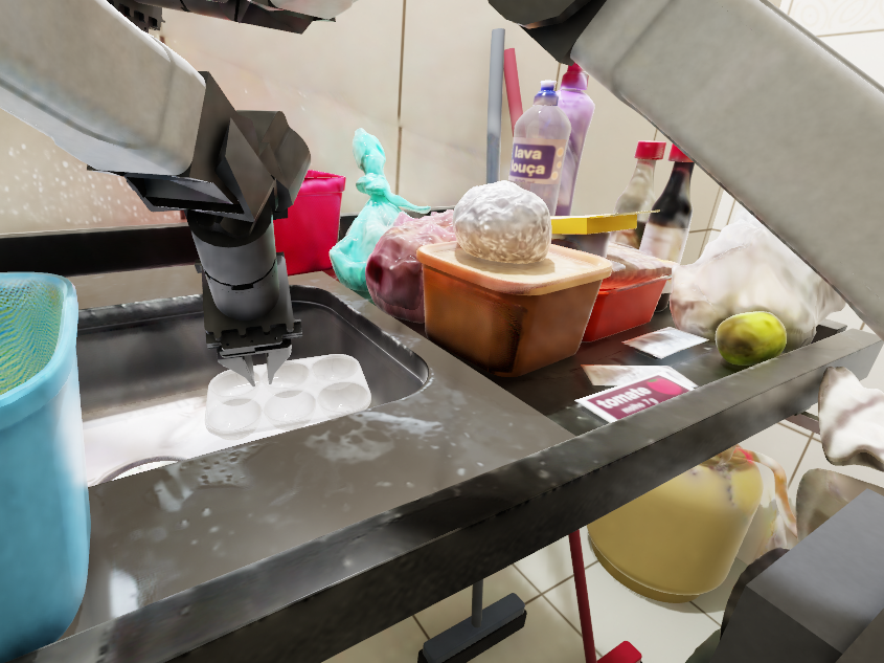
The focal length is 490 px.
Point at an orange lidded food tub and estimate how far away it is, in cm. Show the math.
Location: (489, 337)
Edge pixels: (424, 317), (584, 331)
Apparent size = sqrt((584 - 424)^2 + (331 - 317)^2) = 161 px
Real size ≈ 13.8 cm
Distance = focal length * real size / apparent size = 490 * 13.8 / 161 = 42.0 cm
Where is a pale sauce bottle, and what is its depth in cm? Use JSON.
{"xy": [641, 175], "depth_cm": 54.4}
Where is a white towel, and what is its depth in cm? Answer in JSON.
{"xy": [852, 406], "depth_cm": 38.6}
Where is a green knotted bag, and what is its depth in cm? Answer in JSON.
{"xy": [366, 152], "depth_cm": 65.4}
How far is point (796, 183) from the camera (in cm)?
19.1
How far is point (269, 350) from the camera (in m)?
0.423
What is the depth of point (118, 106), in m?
0.211
